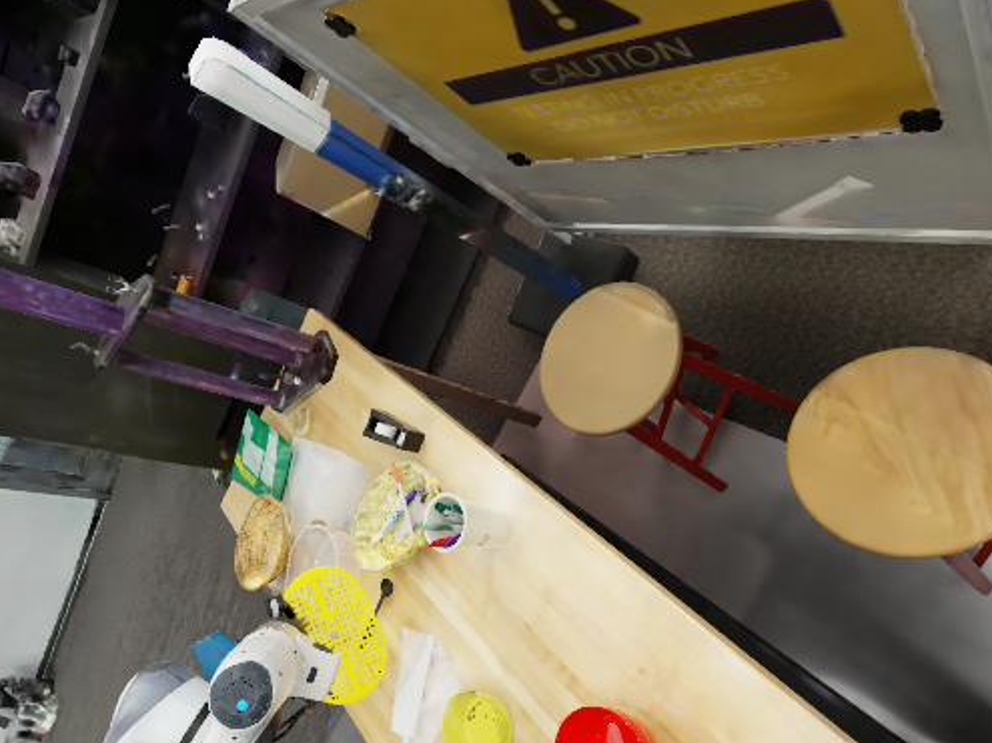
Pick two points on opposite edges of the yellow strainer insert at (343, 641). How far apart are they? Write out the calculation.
Real span ≈ 22.8 cm
Edges: (314, 568), (366, 696)
Apparent span = √((366 - 314)² + (696 - 568)²) = 138 px
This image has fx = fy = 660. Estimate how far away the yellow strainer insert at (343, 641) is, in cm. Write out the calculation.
Distance from the camera = focal length · real span / apparent span = 660 · 22.8 / 138 = 109.0 cm
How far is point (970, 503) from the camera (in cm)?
93.4
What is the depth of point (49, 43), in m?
1.681
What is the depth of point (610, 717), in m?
0.913
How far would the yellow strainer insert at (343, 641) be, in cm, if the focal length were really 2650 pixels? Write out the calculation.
Distance from the camera = focal length · real span / apparent span = 2650 · 22.8 / 138 = 437.8 cm
